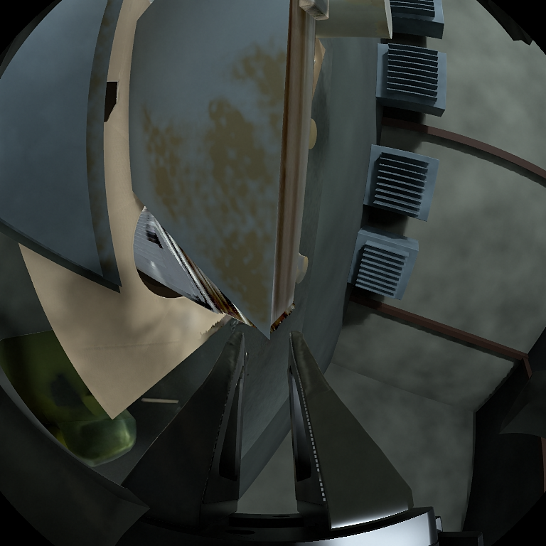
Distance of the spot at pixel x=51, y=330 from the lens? 17.0 inches.
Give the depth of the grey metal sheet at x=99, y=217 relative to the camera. 4.5 inches.
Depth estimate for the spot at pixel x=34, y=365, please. 11.9 inches.
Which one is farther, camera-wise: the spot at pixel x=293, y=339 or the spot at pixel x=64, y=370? The spot at pixel x=64, y=370.
